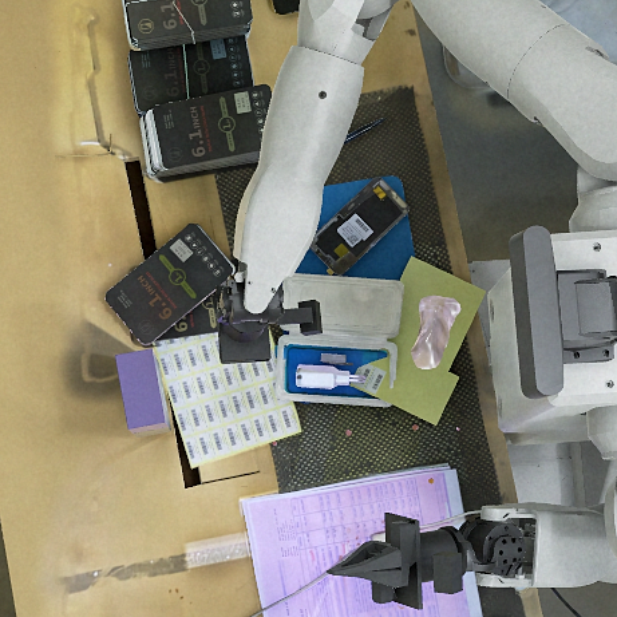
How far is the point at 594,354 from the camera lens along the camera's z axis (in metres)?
2.064

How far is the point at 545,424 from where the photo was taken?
237.7 cm

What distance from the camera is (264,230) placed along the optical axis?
7.867 feet

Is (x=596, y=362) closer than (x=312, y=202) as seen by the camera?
Yes

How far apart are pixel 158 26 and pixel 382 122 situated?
35.6 cm

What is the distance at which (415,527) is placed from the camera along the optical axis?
2.201 m

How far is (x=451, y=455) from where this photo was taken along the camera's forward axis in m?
2.749

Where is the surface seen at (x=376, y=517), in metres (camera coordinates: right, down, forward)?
(0.095, 0.292, 2.730)

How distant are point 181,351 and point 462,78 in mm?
1067

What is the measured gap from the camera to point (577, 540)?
232.1cm

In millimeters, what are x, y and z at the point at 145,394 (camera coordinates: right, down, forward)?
(-215, 113, 2560)

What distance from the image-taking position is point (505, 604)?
272.3cm

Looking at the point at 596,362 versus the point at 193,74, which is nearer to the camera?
the point at 596,362

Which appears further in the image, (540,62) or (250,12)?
(250,12)

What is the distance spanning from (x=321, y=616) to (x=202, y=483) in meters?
0.251

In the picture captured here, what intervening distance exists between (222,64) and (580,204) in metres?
0.735

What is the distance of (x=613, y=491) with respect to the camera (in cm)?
215.5

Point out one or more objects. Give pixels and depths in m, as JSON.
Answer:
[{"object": "black phone screen assembly", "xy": [331, 237], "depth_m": 2.778}, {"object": "yellow-green paper sheet", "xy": [422, 391], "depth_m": 2.742}, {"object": "stained paper forms", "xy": [299, 525], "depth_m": 2.725}]
